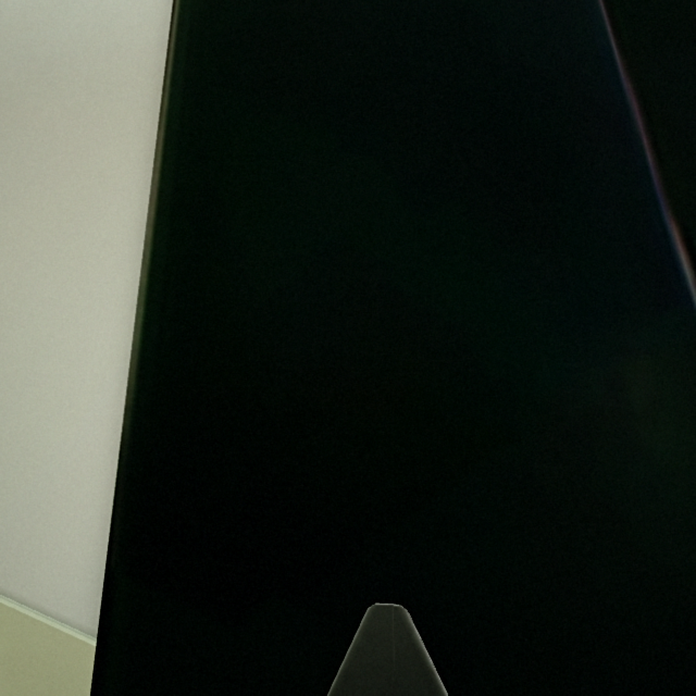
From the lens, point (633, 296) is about 6 inches away.
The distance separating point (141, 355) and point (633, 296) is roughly 4 inches.
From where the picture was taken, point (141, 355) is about 6 inches away.
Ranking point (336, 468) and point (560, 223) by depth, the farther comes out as point (560, 223).
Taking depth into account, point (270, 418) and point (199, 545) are 1 inch apart.
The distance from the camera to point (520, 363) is 6 inches.
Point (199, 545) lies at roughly 5 inches from the camera.
